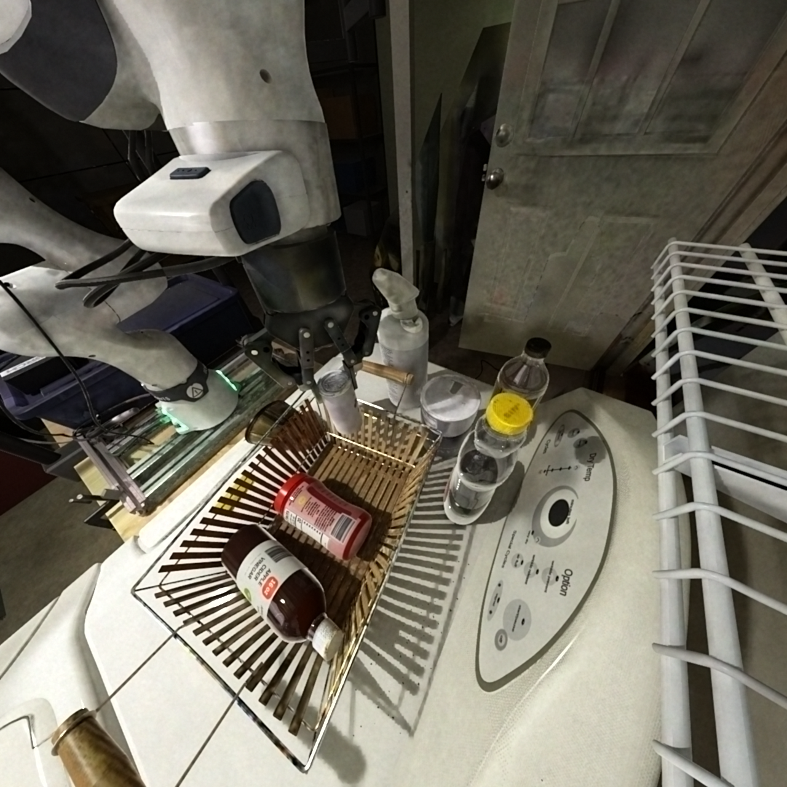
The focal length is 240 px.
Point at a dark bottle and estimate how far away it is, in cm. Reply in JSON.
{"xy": [271, 594], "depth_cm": 27.3}
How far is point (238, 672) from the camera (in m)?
0.230
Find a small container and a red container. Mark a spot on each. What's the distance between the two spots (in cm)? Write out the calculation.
Small container: at (336, 404), depth: about 29.3 cm
Red container: at (344, 542), depth: about 30.9 cm
Offset across the image: about 17.5 cm
Depth offset = 30.9 - 29.3 = 1.6 cm
Total distance = sqrt(offset across the image^2 + depth offset^2) = sqrt(17.5^2 + 1.6^2) = 17.6 cm
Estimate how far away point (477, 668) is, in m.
0.239
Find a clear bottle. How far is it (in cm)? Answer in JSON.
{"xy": [484, 461], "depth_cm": 24.6}
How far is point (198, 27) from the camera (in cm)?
10.1
